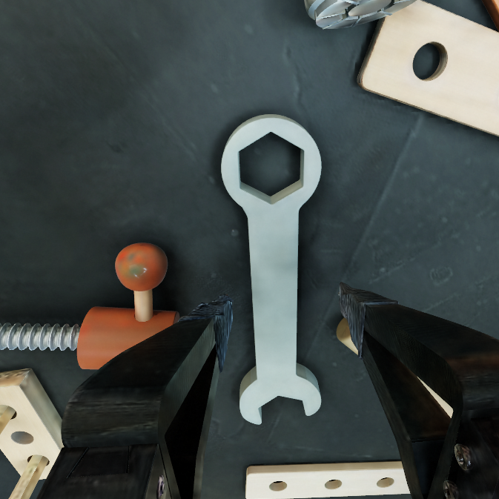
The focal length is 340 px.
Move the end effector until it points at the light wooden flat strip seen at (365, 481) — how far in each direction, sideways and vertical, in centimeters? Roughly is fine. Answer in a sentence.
Shift it 6 cm to the right and 16 cm down.
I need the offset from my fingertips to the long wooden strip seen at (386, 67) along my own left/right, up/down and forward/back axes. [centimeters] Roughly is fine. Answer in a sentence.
It needs 3 cm to the right, 9 cm up and 1 cm forward.
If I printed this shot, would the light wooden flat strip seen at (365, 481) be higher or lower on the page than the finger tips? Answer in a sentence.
The light wooden flat strip seen at (365, 481) is lower in the shot.
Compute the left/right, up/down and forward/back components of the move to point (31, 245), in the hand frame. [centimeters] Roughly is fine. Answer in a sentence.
Go 11 cm to the left, 2 cm up and 1 cm forward.
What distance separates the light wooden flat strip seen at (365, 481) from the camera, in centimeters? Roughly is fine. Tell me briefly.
Close to 23 cm.
